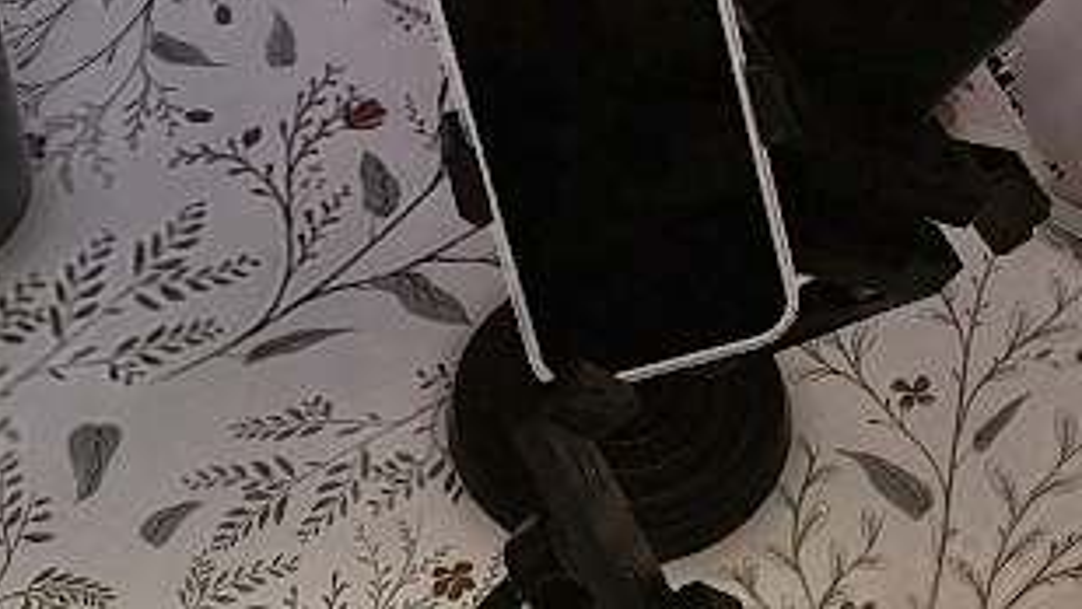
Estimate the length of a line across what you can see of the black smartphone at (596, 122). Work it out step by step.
Physical size ~ 7.3 cm
Endpoints: (476, 155), (745, 83)
Size in pixels = sqrt((745 - 476)**2 + (155 - 83)**2) = 278 px
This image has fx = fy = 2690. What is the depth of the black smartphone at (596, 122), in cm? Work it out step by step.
Distance from the camera = focal length * physical size / size in pixels = 2690 * 7.3 / 278 = 70.6 cm
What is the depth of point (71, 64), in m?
1.046
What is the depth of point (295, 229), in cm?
97.8
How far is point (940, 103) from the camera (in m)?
0.777
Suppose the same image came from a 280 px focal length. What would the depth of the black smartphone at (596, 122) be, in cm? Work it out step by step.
Distance from the camera = focal length * physical size / size in pixels = 280 * 7.3 / 278 = 7.4 cm
